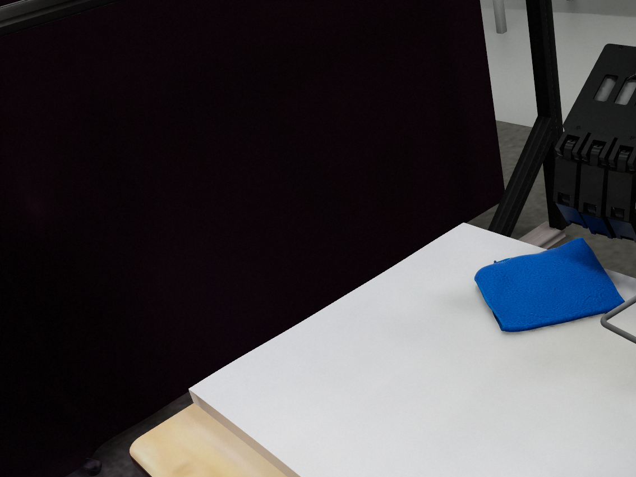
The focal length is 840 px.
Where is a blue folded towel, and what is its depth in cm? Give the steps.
Location: (566, 267)
Edges: (486, 303), (605, 271)
Size in pixels = √((605 − 486)² + (303 − 271)²) = 123 px
Real size ≈ 15.6 cm
Depth = focal length × real size / size in pixels = 840 × 15.6 / 123 = 106.5 cm
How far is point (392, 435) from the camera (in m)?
0.913
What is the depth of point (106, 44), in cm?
176.2
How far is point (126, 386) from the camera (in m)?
1.988
